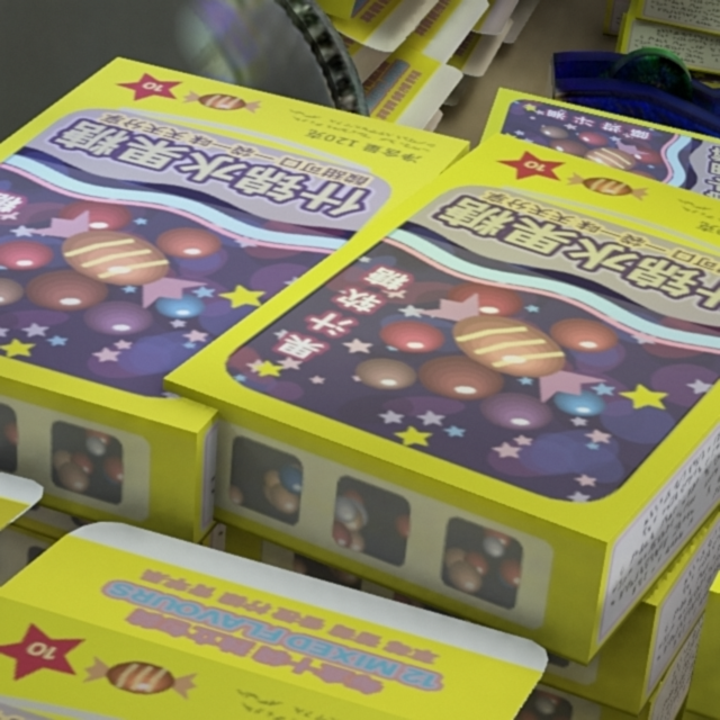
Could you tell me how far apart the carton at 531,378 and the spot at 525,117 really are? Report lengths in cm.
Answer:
56.3 cm
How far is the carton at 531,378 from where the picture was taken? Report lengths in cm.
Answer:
48.5 cm
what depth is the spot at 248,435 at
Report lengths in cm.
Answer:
46.8 cm
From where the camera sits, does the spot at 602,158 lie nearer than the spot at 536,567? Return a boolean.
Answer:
false
